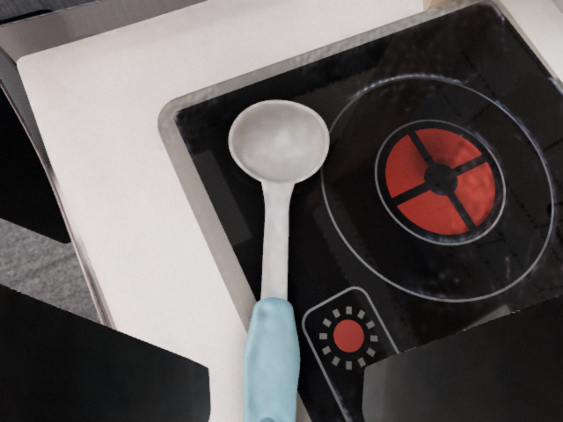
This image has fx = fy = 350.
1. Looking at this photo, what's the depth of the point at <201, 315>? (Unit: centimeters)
~13.4 centimeters
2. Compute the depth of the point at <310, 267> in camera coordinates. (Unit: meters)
~0.139 meters
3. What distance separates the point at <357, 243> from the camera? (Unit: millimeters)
~144 millimeters
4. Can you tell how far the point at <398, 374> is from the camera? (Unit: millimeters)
~55 millimeters
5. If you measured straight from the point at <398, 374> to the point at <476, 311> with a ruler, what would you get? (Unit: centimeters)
~10.5 centimeters
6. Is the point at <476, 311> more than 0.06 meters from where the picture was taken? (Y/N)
Y
